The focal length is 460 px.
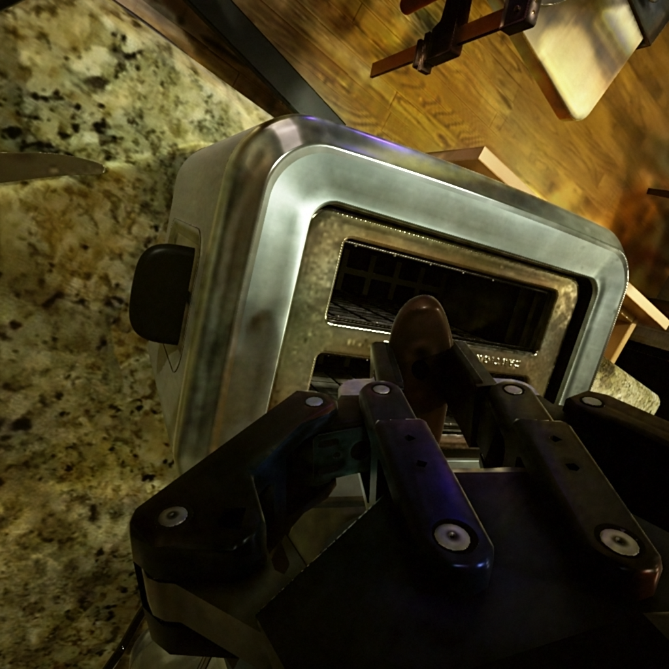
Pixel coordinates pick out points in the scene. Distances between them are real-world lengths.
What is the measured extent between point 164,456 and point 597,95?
0.61m

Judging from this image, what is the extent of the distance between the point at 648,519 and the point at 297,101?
1218 mm

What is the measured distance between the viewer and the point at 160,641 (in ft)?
0.27

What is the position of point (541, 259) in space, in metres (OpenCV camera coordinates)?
(0.112, -0.041, 0.250)

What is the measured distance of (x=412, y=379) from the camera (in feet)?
0.53

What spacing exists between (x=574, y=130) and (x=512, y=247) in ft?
5.83

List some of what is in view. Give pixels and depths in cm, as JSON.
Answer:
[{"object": "dinner knife", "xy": [29, 166], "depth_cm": 29.9}]

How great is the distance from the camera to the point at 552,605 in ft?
0.22

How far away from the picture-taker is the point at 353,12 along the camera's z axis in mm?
1238

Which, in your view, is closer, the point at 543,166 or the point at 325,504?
the point at 325,504

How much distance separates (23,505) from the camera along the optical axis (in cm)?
35.8

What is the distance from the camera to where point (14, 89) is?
288 mm

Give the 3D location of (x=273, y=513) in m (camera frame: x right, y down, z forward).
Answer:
(-0.014, 0.040, 0.103)

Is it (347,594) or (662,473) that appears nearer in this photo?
(347,594)

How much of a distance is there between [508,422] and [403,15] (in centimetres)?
150.8

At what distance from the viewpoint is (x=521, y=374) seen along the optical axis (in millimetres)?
282

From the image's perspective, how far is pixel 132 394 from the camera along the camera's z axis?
0.37 m

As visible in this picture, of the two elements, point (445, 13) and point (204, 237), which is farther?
point (445, 13)
